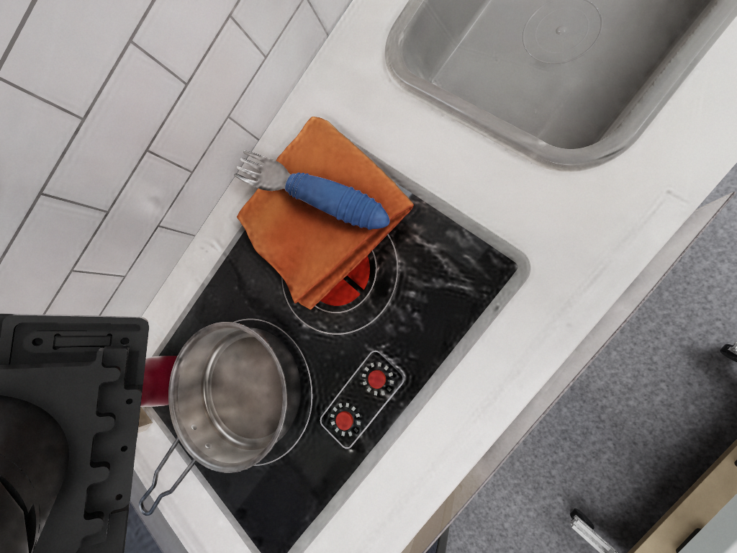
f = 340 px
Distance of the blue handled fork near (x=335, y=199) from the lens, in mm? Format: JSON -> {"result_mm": 226}
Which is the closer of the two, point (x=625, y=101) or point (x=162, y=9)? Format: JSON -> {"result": "point (x=162, y=9)"}
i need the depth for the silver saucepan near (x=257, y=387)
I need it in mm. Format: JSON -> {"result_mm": 257}
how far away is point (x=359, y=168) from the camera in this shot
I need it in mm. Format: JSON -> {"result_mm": 241}
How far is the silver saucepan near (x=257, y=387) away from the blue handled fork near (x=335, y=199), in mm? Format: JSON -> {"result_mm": 151}
